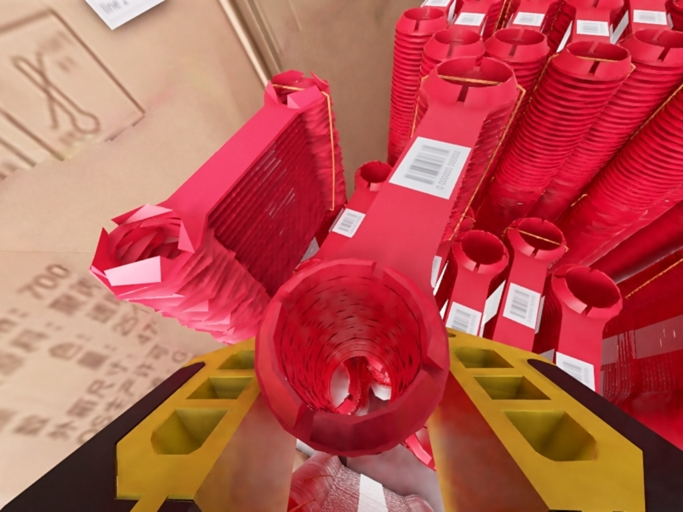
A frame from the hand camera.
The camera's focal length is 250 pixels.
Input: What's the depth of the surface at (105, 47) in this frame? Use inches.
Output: roughly 6.5 in
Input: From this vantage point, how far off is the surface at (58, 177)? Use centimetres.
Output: roughly 16.1 cm
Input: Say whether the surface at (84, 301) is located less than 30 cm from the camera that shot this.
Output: yes
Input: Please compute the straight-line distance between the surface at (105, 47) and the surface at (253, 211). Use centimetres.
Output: roughly 16.3 cm
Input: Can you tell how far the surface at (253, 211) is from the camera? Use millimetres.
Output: roughly 124 mm
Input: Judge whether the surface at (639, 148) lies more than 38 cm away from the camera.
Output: no
